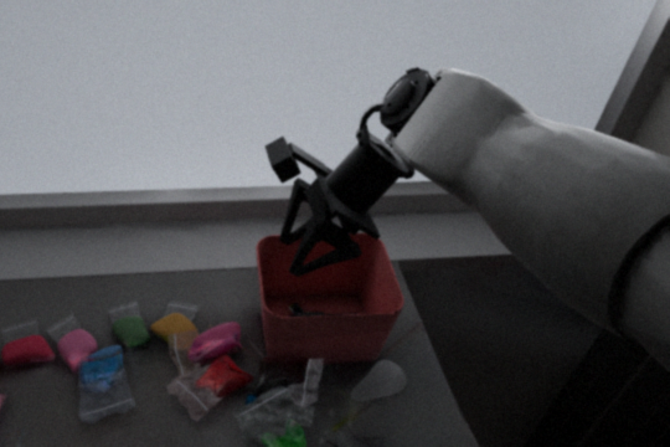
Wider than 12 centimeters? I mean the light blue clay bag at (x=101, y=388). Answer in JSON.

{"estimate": false}

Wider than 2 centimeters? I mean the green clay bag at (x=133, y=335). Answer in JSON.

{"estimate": true}

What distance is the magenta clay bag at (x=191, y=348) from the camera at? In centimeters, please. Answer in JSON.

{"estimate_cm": 73.8}

